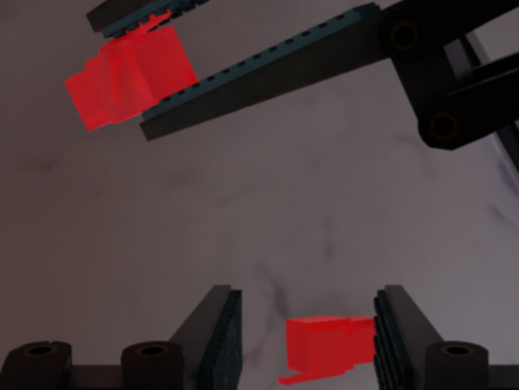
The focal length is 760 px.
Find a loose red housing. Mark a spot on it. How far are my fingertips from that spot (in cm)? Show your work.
Where the fingertips would meet: pixel (307, 330), depth ~ 20.4 cm
Loose red housing: pixel (322, 340), depth ~ 24.9 cm
Forward = object depth - fingertip depth = 24.9 - 20.4 = 4.5 cm
Right of the fingertips ~ 0.5 cm
Down from the fingertips ~ 1.4 cm
Total distance = sqrt(forward**2 + right**2 + down**2) = sqrt(4.5**2 + 0.5**2 + 1.4**2) = 4.7 cm
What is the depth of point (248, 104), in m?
0.17
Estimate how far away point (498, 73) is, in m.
0.18
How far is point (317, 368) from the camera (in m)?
0.25
